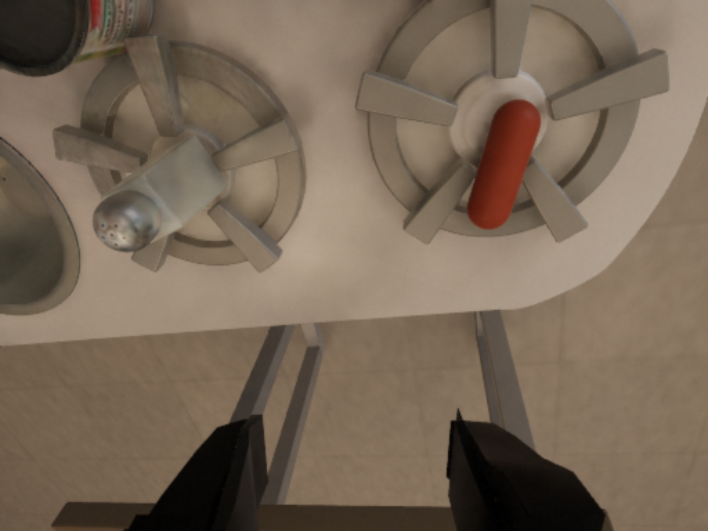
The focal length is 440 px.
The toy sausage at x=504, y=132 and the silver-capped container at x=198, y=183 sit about one hundred fifty-one millimetres from each other.
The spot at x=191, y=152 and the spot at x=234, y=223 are forty-five millimetres apart.
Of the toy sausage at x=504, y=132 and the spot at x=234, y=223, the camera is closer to the toy sausage at x=504, y=132.
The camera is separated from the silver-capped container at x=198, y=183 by two hundred twenty-nine millimetres.
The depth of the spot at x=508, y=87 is two hundred ten millimetres.
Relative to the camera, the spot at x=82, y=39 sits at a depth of one hundred seventy-eight millimetres.
